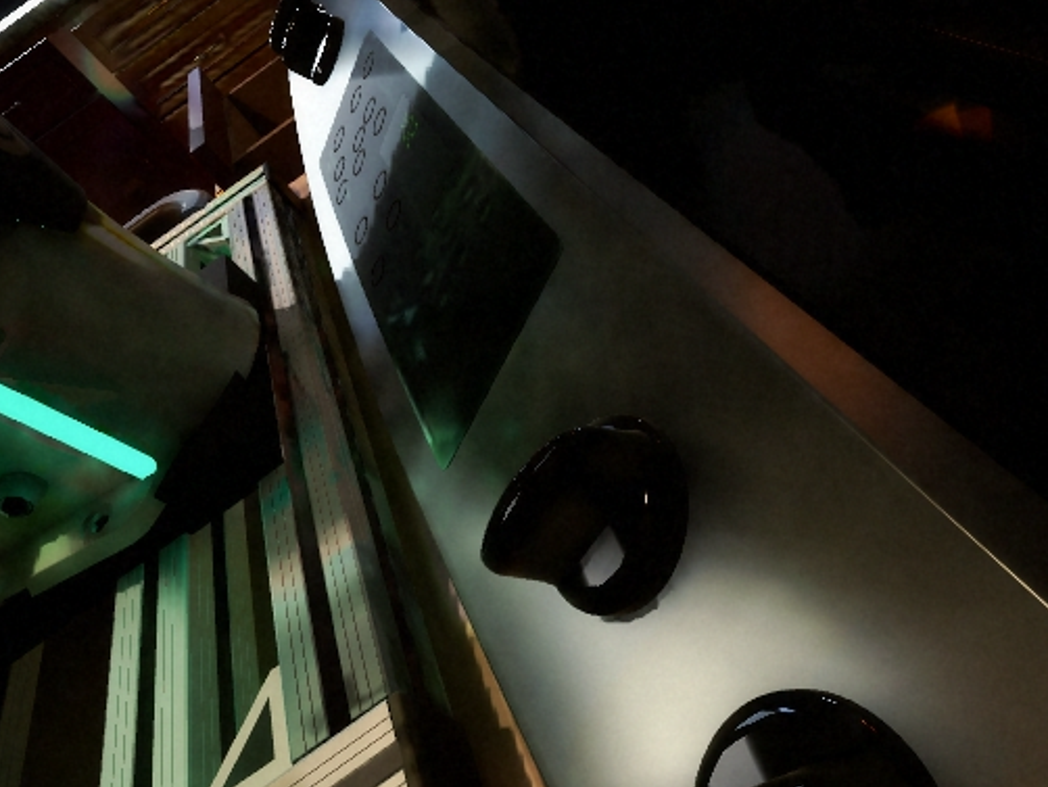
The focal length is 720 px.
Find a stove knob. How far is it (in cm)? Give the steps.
Position in the image: (614, 543)
Edges: (560, 594), (637, 417)
Size in pixels = sqrt((637 - 560)^2 + (594 - 417)^2) = 193 px
True size: about 4.5 cm
Distance = focal length * true size / size in pixels = 720 * 4.5 / 193 = 16.8 cm
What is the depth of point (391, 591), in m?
0.273
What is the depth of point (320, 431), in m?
0.315
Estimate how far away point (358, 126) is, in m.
0.411
